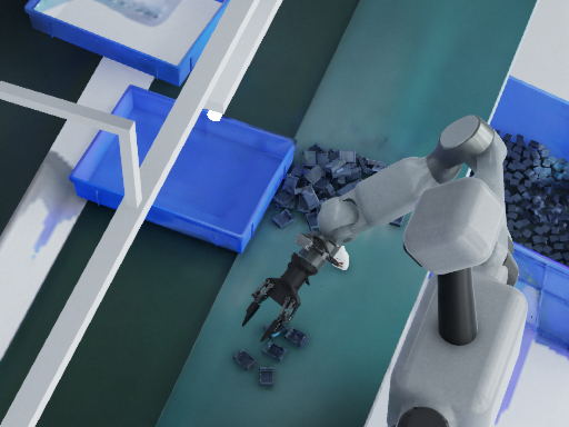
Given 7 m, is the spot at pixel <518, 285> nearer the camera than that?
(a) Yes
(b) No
(a)
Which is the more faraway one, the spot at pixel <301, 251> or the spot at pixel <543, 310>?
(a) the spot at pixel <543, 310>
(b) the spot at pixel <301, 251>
(a)
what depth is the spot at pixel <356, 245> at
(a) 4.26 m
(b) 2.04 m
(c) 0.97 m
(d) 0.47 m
(a)
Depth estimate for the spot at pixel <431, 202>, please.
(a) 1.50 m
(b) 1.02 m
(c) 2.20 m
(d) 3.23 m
(d)
